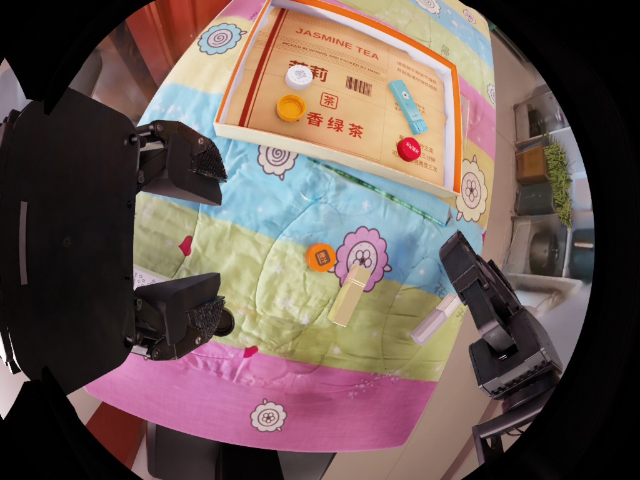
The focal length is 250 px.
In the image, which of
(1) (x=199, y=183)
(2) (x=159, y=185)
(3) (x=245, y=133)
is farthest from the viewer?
(3) (x=245, y=133)

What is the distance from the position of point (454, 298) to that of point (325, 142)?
0.264m

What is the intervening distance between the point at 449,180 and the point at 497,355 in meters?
0.246

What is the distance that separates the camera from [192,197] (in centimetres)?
14.2

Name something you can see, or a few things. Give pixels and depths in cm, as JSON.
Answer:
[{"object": "light orange bottle cap", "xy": [292, 109], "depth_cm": 25.3}, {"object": "turquoise rectangular box", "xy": [417, 124], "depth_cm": 28.9}, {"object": "white bottle cap", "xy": [295, 75], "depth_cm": 24.1}, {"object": "lip gloss", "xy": [429, 322], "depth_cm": 30.2}, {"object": "red bottle cap", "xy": [412, 150], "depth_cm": 28.5}]

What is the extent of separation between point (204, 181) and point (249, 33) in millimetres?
203

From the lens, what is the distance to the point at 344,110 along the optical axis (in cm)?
27.3

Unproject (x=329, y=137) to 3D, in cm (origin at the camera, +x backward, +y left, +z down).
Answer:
(-26.7, -1.1, -11.5)

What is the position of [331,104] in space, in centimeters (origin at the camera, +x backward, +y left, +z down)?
(-26.8, -1.4, -16.0)

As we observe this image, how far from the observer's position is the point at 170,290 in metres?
0.114

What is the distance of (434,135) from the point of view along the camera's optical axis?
0.312 metres

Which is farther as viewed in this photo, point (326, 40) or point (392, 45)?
point (392, 45)

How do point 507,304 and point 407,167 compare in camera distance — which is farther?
point 407,167

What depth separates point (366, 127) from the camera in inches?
11.04

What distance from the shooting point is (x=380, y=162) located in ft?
0.937

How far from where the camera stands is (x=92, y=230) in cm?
4.9

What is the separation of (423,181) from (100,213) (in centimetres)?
29.1

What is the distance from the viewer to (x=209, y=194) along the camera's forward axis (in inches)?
6.15
